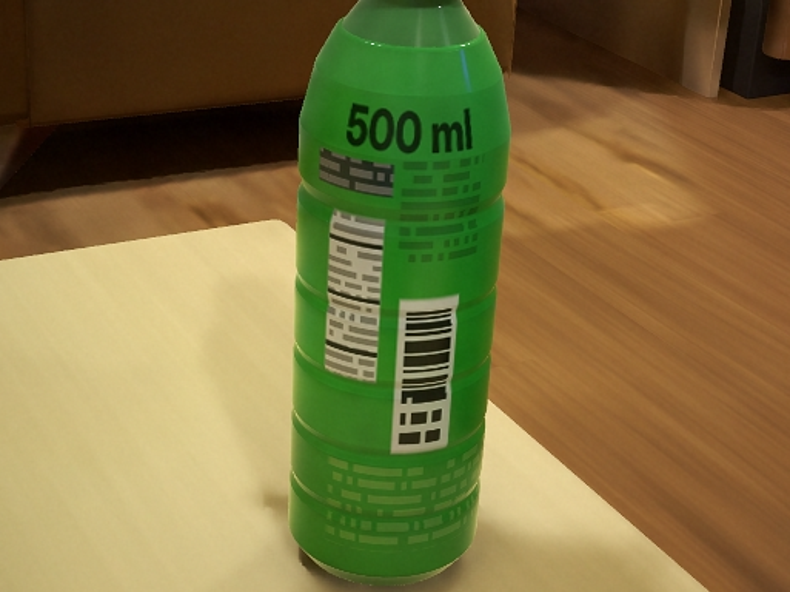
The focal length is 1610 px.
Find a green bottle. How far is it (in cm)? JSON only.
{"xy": [381, 358], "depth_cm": 47.1}
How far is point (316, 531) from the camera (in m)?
0.505
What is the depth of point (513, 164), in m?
2.138
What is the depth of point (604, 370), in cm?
162.1
